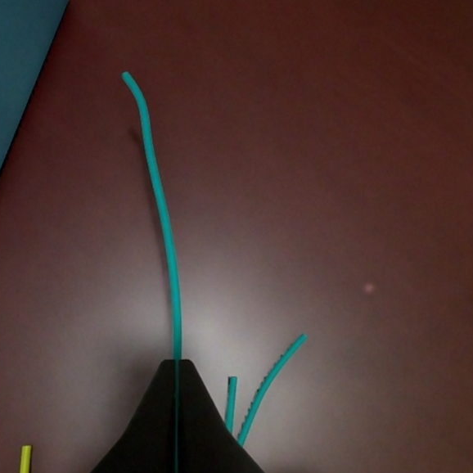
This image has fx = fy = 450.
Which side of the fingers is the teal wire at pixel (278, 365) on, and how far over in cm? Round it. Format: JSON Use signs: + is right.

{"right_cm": 3}

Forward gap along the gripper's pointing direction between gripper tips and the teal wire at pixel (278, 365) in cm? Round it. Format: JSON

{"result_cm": 3}

